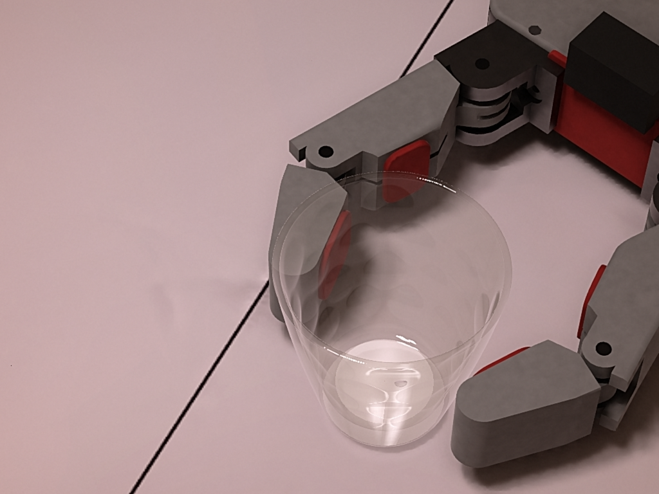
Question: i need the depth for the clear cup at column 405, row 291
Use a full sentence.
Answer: In camera coordinates, the clear cup at column 405, row 291 has a depth of 75.7 centimeters.

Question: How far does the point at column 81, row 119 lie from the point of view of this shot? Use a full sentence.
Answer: Seen from the camera, the point at column 81, row 119 lies at a depth of 85.0 centimeters.

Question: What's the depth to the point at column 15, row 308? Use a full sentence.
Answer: The distance from the camera to the point at column 15, row 308 is 79.4 centimeters.

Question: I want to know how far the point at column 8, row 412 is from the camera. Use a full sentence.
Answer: From the lens, the point at column 8, row 412 is about 76.6 centimeters away.

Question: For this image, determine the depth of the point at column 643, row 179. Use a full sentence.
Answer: The camera's distance to the point at column 643, row 179 comes out to 80.4 centimeters.

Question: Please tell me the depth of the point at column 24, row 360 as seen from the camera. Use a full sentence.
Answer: Relative to the camera, the point at column 24, row 360 sits at a depth of 78.0 centimeters.

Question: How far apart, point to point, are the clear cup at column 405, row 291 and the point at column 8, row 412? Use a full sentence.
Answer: The clear cup at column 405, row 291 and the point at column 8, row 412 sit about 16.1 centimeters from each other.

